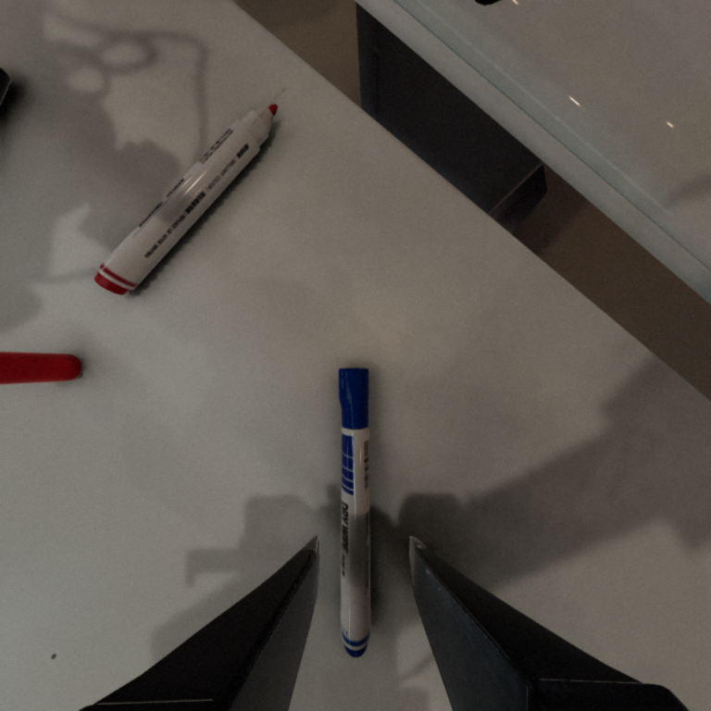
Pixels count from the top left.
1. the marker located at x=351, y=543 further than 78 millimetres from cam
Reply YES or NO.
YES
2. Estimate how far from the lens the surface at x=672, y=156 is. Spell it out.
one hundred thirty-five millimetres
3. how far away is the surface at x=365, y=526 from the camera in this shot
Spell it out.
one hundred twelve millimetres
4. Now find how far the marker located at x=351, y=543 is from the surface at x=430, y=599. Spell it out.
forty-one millimetres
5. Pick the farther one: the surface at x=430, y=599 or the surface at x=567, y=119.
the surface at x=567, y=119
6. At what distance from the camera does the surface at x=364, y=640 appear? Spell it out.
one hundred ten millimetres
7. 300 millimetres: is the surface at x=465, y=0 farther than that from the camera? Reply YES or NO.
NO
